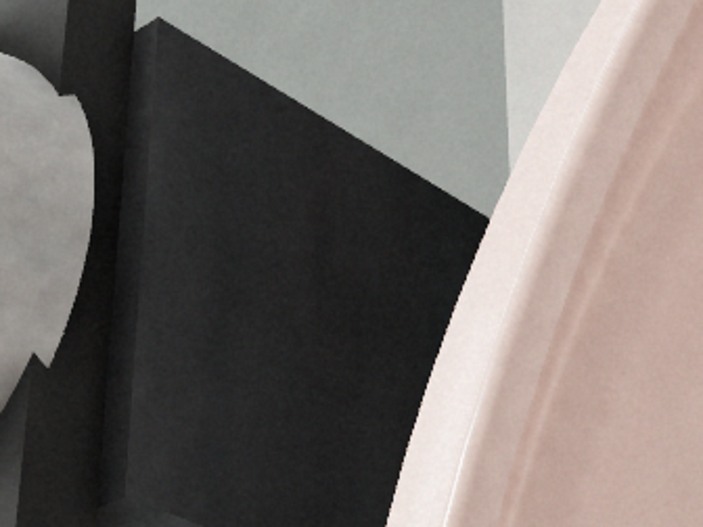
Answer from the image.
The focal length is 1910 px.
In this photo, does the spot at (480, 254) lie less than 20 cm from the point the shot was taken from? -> Yes
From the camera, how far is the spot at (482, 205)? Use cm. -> 153.4 cm
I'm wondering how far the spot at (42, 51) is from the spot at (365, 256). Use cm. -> 10.8 cm
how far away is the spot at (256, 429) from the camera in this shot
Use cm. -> 48.9 cm
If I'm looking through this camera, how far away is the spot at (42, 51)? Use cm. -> 50.8 cm
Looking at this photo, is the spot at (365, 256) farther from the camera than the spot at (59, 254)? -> Yes
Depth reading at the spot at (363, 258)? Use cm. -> 54.8 cm
